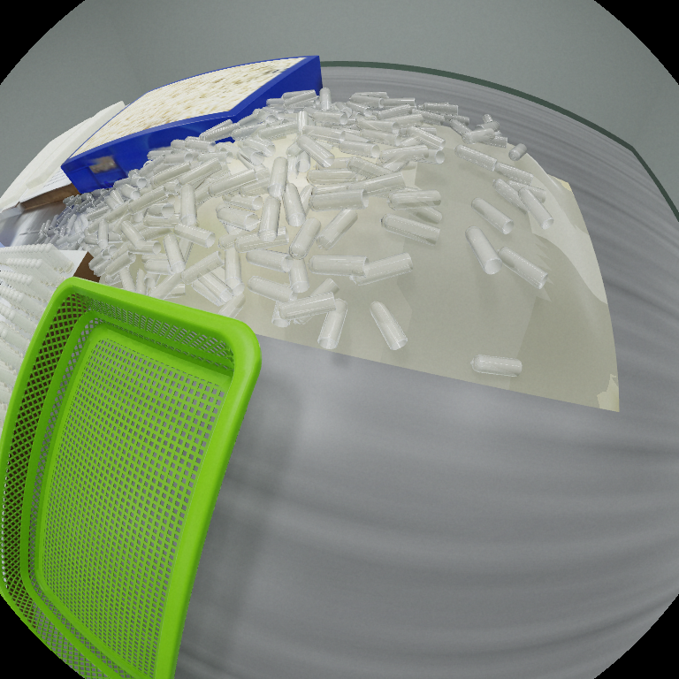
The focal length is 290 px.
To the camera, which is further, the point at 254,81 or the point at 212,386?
the point at 254,81

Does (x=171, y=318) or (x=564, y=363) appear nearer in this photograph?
(x=171, y=318)

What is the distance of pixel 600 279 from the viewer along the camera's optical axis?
0.27 metres

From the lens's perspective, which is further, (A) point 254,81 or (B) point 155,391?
(A) point 254,81

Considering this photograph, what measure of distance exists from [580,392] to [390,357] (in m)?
0.20

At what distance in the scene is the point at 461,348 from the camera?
236 mm

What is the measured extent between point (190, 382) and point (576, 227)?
1.690ft

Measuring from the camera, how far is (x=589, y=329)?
0.22m

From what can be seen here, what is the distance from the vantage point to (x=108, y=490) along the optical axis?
0.21 metres

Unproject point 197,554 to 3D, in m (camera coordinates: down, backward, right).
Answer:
(0.133, -0.131, -0.088)

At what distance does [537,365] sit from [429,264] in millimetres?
137

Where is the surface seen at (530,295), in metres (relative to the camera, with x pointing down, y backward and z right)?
(-0.037, -0.207, 0.160)

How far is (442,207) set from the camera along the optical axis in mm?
237

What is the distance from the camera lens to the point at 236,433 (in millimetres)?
166

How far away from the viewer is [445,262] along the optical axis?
0.717 feet

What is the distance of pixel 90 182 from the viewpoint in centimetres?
41.3

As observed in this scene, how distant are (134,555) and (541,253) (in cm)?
48.2
